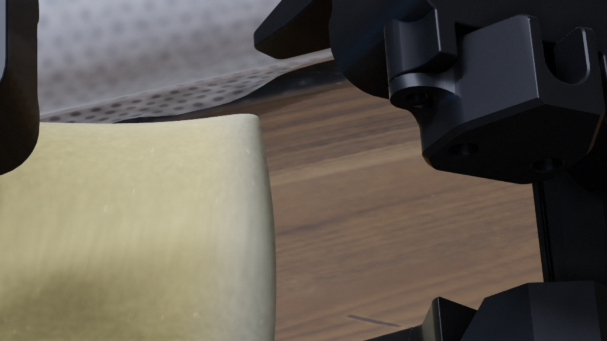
camera range gap the point at x=257, y=339 over the point at x=463, y=338 (millimeters) = 104
distance from camera to the point at x=17, y=113 (millimeters) = 376
distance camera to the point at x=156, y=299 (millimeters) = 483
depth of the point at x=72, y=127 (millimeters) = 502
the point at x=41, y=304 depth (from camera) (millimeters) = 479
depth to the point at x=210, y=338 (millimeters) = 482
